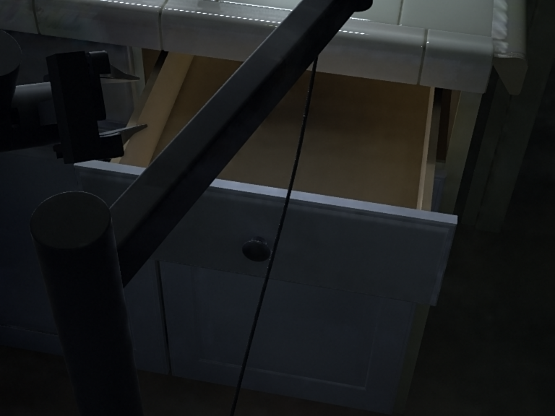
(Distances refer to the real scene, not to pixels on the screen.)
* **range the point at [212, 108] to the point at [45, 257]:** 0.16 metres
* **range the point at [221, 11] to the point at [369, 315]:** 0.58 metres
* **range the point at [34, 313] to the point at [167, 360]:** 0.25 metres
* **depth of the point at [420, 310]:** 1.41 metres
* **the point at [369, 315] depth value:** 1.42 metres
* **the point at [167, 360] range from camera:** 1.65 metres
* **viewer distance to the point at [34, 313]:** 1.60 metres
